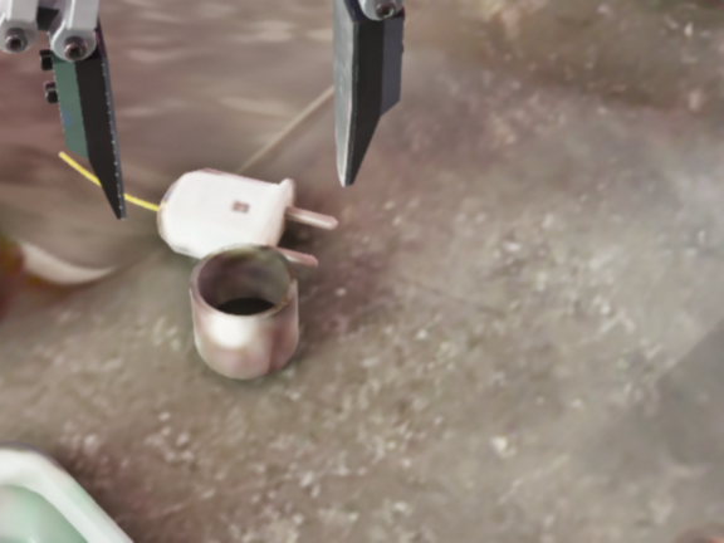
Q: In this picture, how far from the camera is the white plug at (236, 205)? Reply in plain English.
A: 47.2 cm or so.
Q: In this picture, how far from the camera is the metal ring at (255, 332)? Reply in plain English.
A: 42.9 cm or so.
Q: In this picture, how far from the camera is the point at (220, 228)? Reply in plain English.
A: 46.6 cm or so.
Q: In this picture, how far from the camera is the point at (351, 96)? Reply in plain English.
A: 38.2 cm or so.
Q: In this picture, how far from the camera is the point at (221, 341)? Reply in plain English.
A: 43.3 cm or so.
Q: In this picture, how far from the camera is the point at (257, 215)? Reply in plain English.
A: 46.9 cm or so.
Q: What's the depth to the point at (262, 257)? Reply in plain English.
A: It's 44.5 cm away.
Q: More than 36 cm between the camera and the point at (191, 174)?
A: yep
